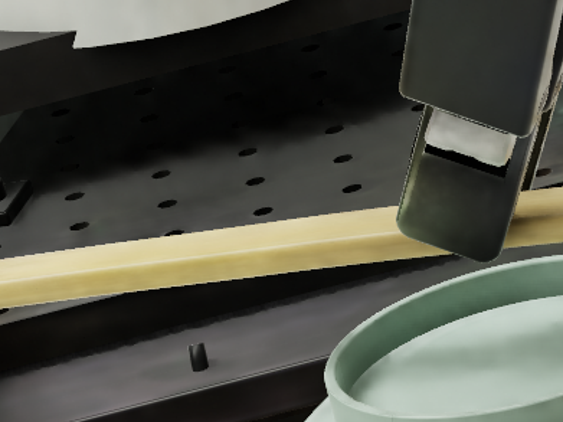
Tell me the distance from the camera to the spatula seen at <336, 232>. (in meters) It's roughly 1.11 m from the lens.
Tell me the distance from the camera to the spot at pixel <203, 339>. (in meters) It's roughly 1.48 m from the lens.
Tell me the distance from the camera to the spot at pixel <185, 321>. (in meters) It's roughly 1.49 m from the lens.
